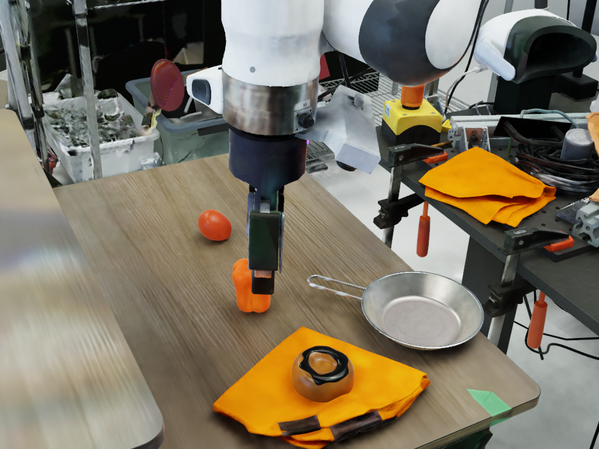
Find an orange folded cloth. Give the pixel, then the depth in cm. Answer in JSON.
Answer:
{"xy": [489, 194], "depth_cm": 106.4}

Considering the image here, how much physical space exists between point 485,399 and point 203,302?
1.096ft

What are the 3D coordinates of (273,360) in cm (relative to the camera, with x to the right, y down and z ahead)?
(-2.7, 14.0, 78.7)

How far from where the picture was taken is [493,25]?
4.204 ft

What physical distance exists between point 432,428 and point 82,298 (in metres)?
0.353

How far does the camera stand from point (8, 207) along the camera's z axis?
0.807m

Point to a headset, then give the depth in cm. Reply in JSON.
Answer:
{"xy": [567, 49], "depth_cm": 133.6}

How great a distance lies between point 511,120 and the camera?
3.819ft

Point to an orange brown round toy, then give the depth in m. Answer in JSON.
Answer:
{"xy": [330, 376], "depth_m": 0.732}

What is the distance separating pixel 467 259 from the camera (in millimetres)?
1198

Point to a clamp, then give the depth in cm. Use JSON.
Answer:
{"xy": [388, 213], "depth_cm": 118.7}

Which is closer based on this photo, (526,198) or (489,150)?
(526,198)

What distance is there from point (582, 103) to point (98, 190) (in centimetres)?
90.7

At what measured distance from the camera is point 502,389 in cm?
78.9

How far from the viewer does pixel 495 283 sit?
39.14 inches

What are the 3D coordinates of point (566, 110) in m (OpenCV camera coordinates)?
(0.490, -0.209, 1.405)

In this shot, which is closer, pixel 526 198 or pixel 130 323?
pixel 130 323

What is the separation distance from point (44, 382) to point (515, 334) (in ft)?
5.134

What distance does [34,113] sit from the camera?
194.6cm

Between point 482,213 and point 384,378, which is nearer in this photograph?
point 384,378

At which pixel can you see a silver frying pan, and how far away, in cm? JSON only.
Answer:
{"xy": [427, 324], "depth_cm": 87.0}

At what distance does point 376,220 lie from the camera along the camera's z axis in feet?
3.943
